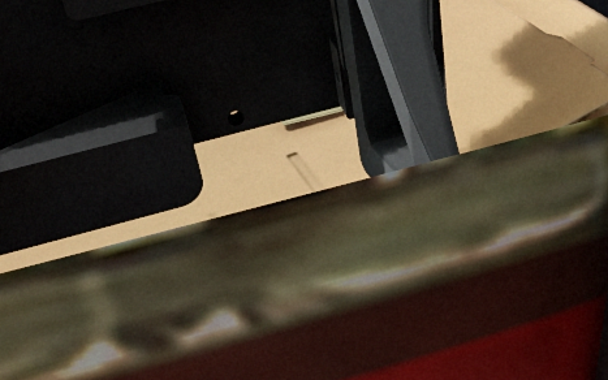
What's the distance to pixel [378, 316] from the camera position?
The camera is 74 mm from pixel [378, 316].

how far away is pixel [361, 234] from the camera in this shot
The depth is 70 mm.

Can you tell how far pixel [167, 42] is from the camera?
The camera is 225 mm from pixel [167, 42].

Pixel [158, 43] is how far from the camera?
I'd say 224 mm.

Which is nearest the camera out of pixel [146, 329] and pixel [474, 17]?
It looks like pixel [146, 329] is nearer.

